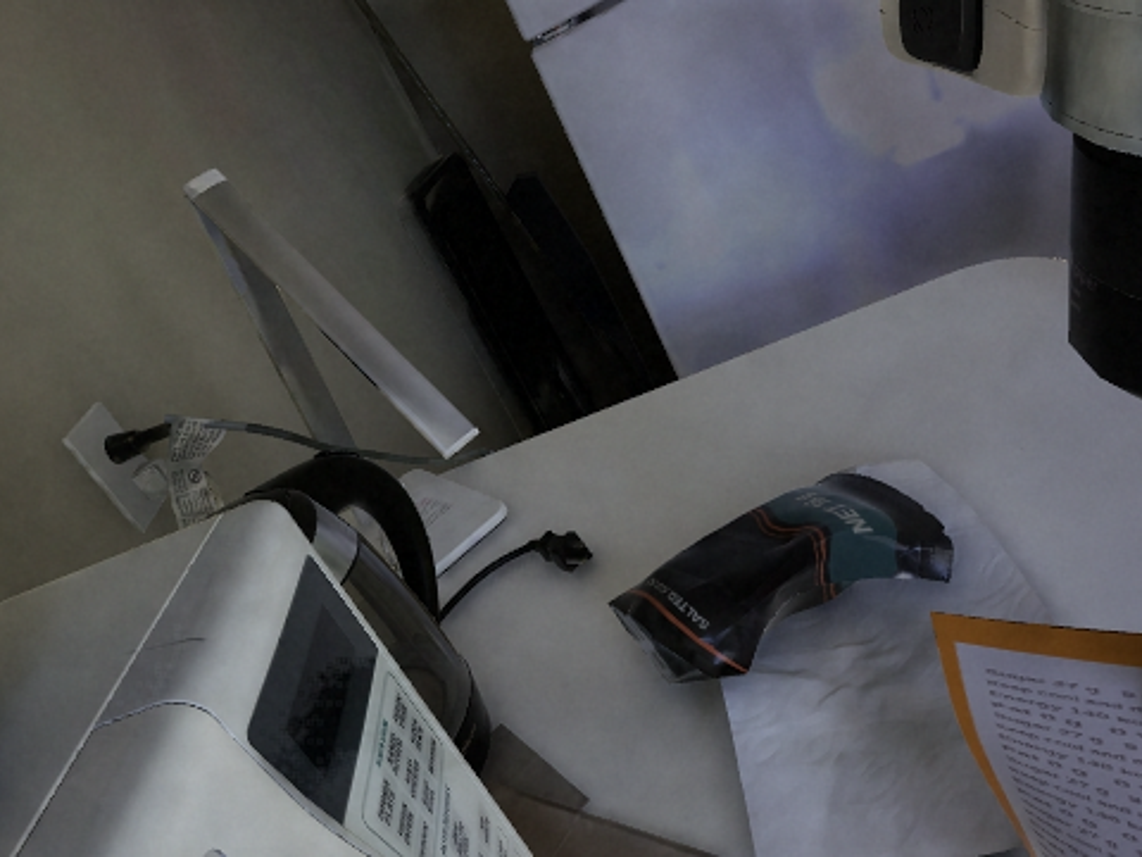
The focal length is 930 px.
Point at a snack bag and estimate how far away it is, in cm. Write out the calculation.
Pixel: (786, 574)
Opposite edges: (638, 641), (925, 511)
Size in pixels = √((925 − 638)² + (641 − 511)²) = 315 px
True size ≈ 18.6 cm
Distance = focal length × true size / size in pixels = 930 × 18.6 / 315 = 54.9 cm
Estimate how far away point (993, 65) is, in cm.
19.4
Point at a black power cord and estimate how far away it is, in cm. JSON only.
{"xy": [550, 543], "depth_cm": 75.5}
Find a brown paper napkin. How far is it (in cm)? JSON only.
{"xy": [548, 784], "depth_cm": 56.9}
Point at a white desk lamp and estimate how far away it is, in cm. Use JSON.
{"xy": [248, 267], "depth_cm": 81.6}
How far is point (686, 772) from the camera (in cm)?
53.1
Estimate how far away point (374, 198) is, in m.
1.769
